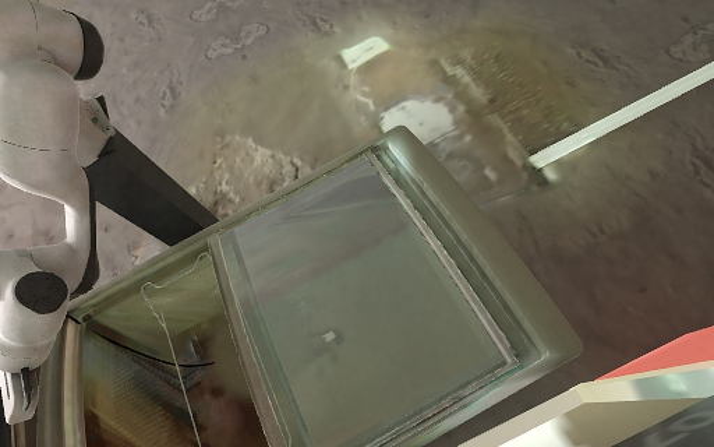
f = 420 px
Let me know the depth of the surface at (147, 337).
52.9 inches
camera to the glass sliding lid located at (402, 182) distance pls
40.6 inches
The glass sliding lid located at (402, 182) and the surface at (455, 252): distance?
9.1 inches
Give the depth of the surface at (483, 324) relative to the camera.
32.1 inches
